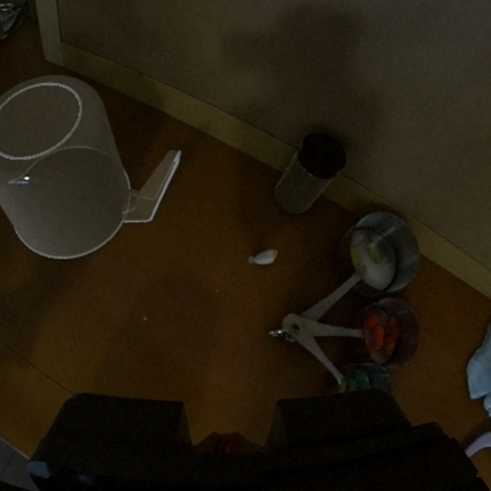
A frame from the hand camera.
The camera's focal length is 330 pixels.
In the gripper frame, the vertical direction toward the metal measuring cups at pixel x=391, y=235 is up.
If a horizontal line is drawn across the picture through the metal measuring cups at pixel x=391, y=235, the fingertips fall below it.
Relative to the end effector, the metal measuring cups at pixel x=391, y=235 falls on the right.
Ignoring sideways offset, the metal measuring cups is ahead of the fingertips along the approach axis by 21.4 centimeters.
